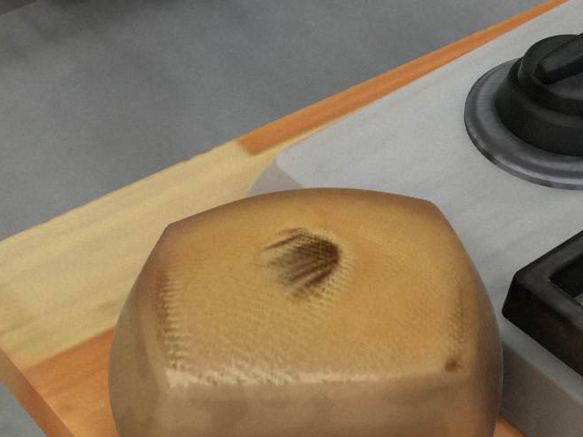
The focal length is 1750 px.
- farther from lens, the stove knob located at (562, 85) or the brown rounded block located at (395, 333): stove knob
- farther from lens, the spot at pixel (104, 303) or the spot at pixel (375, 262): spot at pixel (104, 303)
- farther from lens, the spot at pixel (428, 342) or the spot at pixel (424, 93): spot at pixel (424, 93)
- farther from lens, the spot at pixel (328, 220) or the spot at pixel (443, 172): spot at pixel (443, 172)
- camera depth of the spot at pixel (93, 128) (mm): 1358
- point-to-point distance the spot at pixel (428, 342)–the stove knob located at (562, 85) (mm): 110
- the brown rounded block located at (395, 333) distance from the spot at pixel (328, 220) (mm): 33
